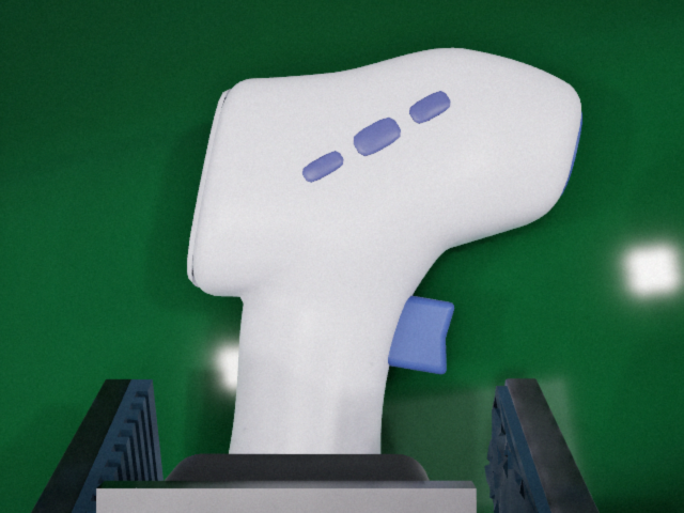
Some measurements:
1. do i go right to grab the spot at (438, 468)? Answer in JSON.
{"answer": true}
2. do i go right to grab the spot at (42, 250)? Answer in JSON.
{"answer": false}
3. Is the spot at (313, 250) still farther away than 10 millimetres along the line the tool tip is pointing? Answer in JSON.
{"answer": true}
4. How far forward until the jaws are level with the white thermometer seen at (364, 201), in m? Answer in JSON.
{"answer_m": 0.037}
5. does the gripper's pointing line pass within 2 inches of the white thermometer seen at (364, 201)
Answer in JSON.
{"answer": true}
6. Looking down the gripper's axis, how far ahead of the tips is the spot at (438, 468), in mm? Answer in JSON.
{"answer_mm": 37}
